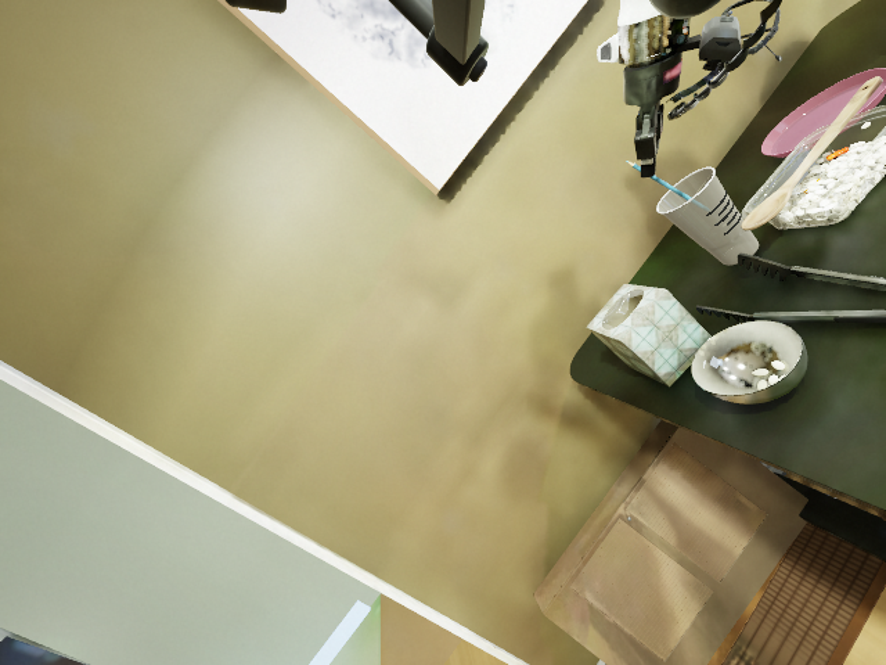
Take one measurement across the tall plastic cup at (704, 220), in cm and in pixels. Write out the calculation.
Physical span ~ 18.3 cm
Opposite edges: (679, 181), (731, 264)
Span in pixels = sqrt((731 - 679)**2 + (264 - 181)**2) = 98 px
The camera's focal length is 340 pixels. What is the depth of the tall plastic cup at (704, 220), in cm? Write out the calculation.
Distance = focal length * physical span / span in pixels = 340 * 18.3 / 98 = 63.5 cm
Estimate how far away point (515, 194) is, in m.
0.81
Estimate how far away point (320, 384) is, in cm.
76.9
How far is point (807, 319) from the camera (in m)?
0.45
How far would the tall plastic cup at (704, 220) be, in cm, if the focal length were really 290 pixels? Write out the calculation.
Distance = focal length * physical span / span in pixels = 290 * 18.3 / 98 = 54.2 cm
